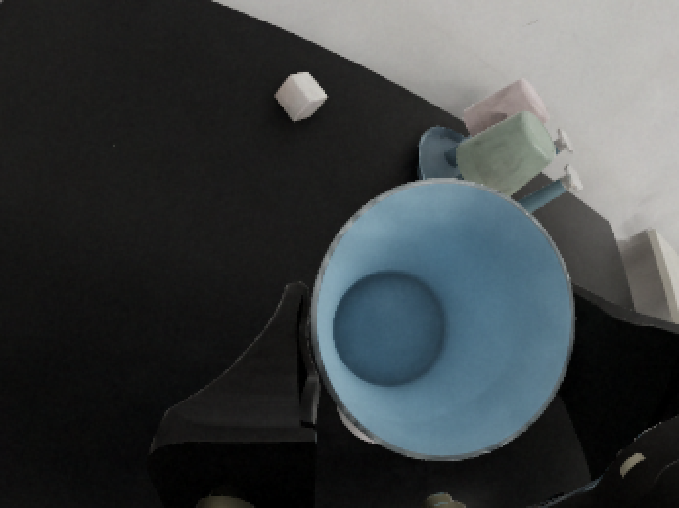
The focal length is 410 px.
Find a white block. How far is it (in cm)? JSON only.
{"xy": [302, 106], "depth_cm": 35.4}
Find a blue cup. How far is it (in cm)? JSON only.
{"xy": [468, 368], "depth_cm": 13.9}
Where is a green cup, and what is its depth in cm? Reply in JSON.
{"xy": [521, 141], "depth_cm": 32.4}
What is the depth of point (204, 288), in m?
0.261
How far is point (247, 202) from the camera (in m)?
0.307
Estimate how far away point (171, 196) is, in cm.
27.6
